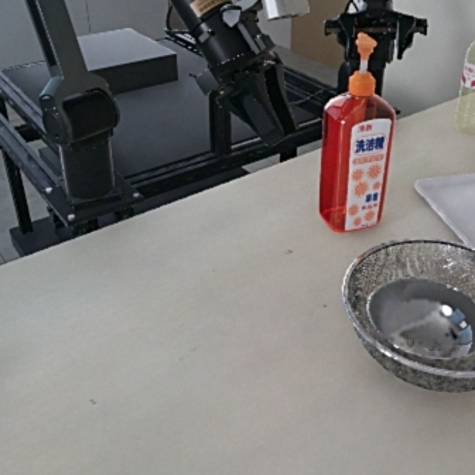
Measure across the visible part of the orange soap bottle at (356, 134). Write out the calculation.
Real size ~ 28.8 cm
Edges: (346, 231), (368, 37)
Size in pixels = sqrt((368 - 346)**2 + (231 - 37)**2) = 195 px
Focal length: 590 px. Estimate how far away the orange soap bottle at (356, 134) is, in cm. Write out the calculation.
Distance = focal length * real size / size in pixels = 590 * 28.8 / 195 = 87.1 cm
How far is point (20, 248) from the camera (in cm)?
165.7
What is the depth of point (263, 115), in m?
0.610
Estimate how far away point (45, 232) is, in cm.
171.8
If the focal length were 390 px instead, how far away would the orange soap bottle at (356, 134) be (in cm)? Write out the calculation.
Distance = focal length * real size / size in pixels = 390 * 28.8 / 195 = 57.6 cm
